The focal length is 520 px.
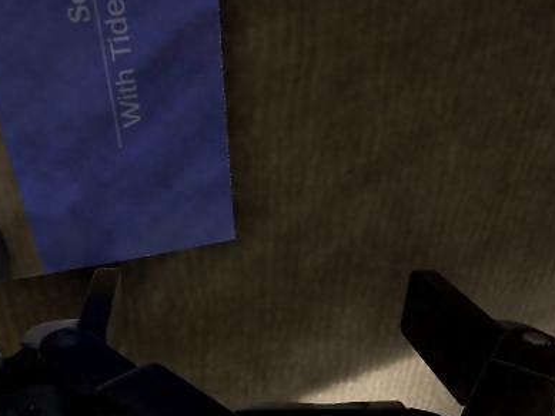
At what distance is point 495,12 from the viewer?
14.7cm

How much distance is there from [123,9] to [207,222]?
2.17 inches

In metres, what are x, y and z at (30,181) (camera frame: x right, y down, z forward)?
(-0.059, -0.007, 0.116)

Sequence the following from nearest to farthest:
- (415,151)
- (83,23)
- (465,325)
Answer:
(83,23) < (465,325) < (415,151)

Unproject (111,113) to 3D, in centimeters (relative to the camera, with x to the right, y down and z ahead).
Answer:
(-3.8, -2.2, 11.5)

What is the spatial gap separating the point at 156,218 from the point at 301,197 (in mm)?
46

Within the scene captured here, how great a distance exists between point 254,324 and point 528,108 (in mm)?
102

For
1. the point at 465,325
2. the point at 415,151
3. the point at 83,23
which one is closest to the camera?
the point at 83,23

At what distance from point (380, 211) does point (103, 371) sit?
0.102 m

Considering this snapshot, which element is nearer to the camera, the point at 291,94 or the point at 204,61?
the point at 204,61

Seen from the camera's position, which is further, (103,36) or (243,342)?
(243,342)

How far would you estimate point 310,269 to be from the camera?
0.171 meters

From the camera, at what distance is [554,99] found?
16.4 centimetres

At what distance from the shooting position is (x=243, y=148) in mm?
143

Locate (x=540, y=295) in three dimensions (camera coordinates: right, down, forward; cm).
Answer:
(9.1, 3.2, 20.3)

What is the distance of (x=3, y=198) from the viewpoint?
0.116 m

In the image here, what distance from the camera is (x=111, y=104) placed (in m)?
0.115

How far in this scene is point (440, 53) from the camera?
148 mm

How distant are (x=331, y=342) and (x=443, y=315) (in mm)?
54

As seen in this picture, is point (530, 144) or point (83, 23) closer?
point (83, 23)

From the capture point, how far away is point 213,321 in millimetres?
169

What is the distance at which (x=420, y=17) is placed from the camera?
0.142 m

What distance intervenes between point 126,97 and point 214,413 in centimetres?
7.2
